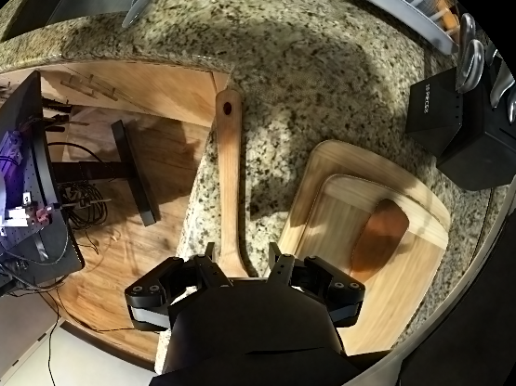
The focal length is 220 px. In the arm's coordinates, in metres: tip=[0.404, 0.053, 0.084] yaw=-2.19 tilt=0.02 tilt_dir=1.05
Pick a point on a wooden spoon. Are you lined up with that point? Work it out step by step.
Wooden spoon: at (236, 269)
Going straight down, the gripper lands at: (241, 229)
Error right in the image ≈ -0.005 m
Error up in the image ≈ -0.049 m
Image right, in the arm's axes = (cos(yaw), sin(yaw)) = (cos(-2.19), sin(-2.19)) = (-0.580, -0.814)
Image up, in the arm's axes = (-sin(yaw), cos(yaw)) = (0.814, -0.580)
Move = error right × image right + error up × image up = -0.005 × (-0.580, -0.814) + (-0.049) × (0.814, -0.580) = (-0.037, 0.032) m
Goal = tip + move = (0.404, 0.053) + (-0.037, 0.032) = (0.367, 0.085) m
Length of the move = √((-0.037)² + 0.032²) = 0.049 m
Lined up (within 0.02 m)? 0.049 ≥ 0.02, so no
